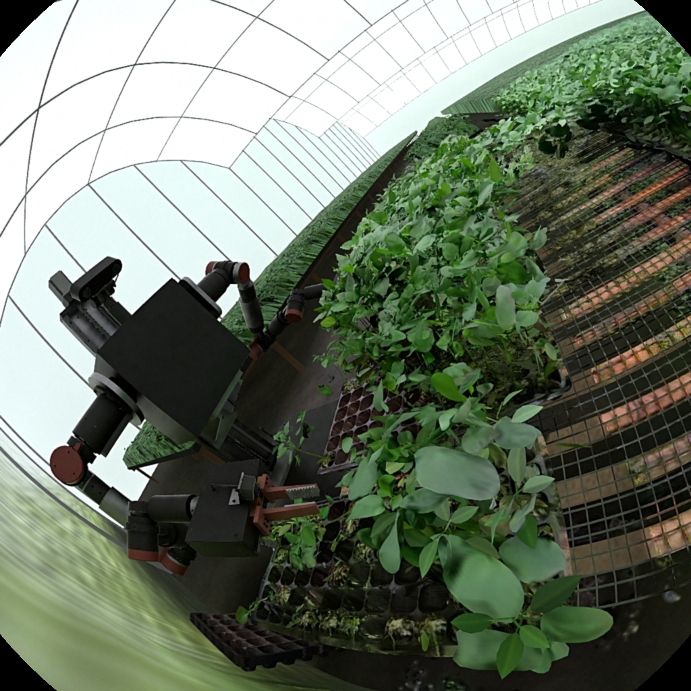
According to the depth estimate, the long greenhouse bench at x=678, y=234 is 13 in from the camera.
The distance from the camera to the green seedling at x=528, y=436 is 8 in.
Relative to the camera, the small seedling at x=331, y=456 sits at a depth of 25 in.
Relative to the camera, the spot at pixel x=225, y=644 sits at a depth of 14 in.
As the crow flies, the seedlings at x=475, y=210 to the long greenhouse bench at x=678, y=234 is 18 in.
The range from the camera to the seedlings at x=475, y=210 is 20 in.
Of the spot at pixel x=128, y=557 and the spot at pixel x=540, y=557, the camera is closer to the spot at pixel x=540, y=557.
